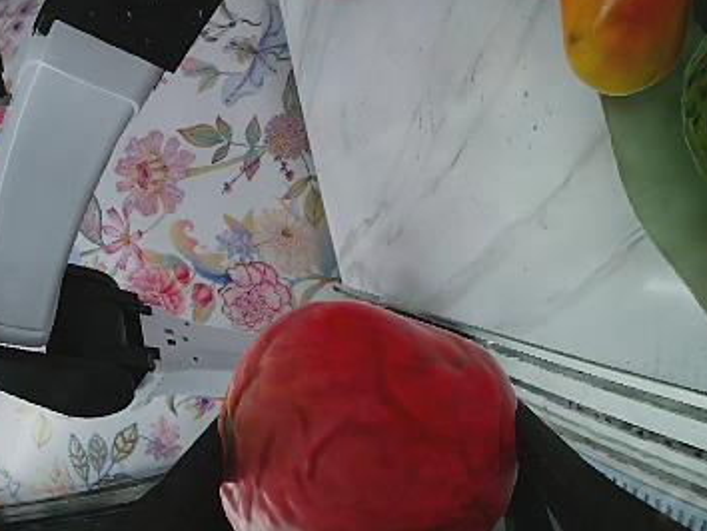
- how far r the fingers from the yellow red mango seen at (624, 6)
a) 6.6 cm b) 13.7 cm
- b
